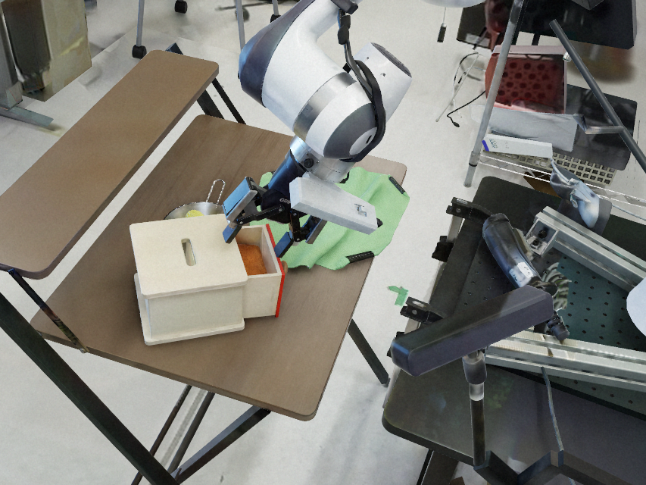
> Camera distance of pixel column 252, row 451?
It's about 176.4 cm away.
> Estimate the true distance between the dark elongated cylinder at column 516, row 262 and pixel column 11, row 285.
Estimated: 151.2 cm.
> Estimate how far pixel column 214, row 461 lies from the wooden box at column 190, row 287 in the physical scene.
roughly 83.8 cm
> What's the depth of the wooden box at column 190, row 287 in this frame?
Depth: 103.0 cm.
